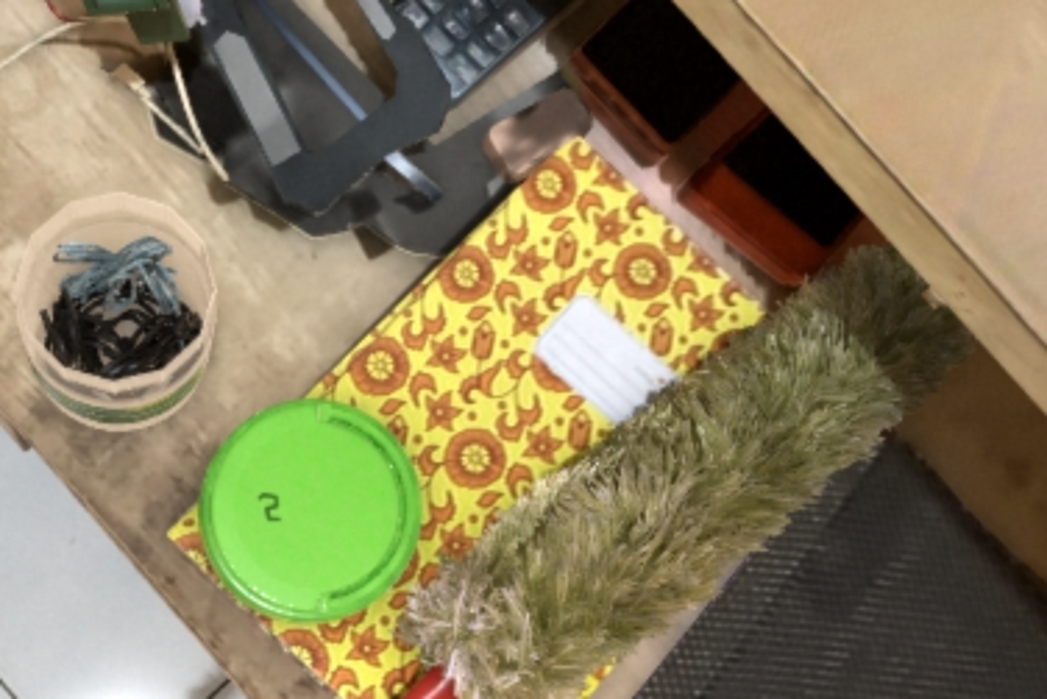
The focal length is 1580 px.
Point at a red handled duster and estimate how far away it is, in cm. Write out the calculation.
Pixel: (597, 580)
Endpoints: (493, 523), (612, 665)
Apparent span = √((612 - 493)² + (665 - 523)²) = 185 px
True span ≈ 9.2 cm
Distance = focal length · true span / apparent span = 1580 · 9.2 / 185 = 78.6 cm
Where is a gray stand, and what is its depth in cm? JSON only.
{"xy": [377, 154], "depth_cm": 81.4}
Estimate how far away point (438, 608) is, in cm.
79.8
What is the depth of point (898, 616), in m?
0.89
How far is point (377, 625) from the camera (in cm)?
80.9
